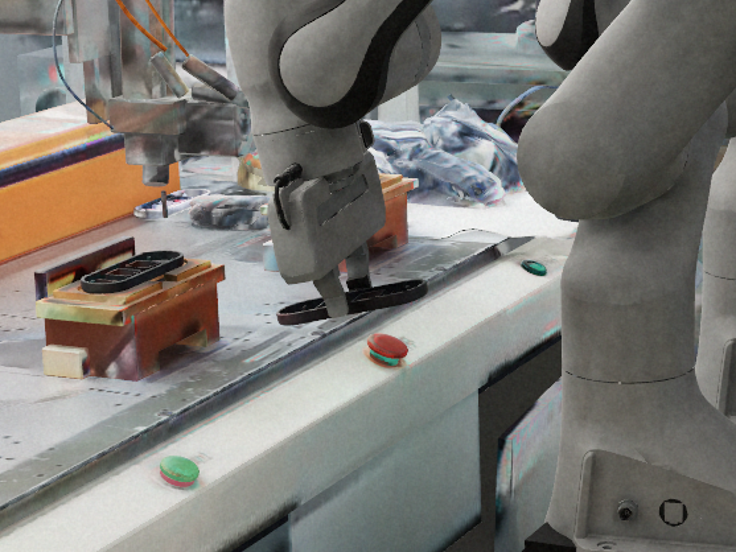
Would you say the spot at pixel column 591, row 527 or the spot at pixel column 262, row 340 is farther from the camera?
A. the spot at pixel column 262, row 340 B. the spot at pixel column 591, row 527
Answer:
A. the spot at pixel column 262, row 340
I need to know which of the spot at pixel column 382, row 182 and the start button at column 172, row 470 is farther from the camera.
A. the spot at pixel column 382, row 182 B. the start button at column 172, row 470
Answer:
A. the spot at pixel column 382, row 182
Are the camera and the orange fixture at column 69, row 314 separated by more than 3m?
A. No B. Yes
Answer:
A. No
